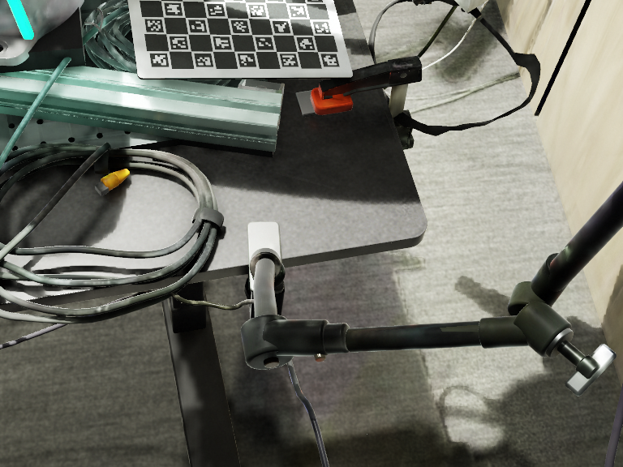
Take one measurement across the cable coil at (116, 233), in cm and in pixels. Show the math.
True span ≈ 16.5 cm
Edge pixels: (18, 233), (216, 233)
Span in pixels = 216 − 18 = 198 px
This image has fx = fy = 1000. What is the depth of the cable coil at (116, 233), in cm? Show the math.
Distance from the camera = focal length × true span / span in pixels = 1000 × 16.5 / 198 = 83.3 cm
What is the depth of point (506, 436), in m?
1.614
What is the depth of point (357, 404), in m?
1.622
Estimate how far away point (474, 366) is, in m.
1.669
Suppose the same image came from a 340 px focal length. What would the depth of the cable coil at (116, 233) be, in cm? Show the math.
Distance from the camera = focal length × true span / span in pixels = 340 × 16.5 / 198 = 28.3 cm
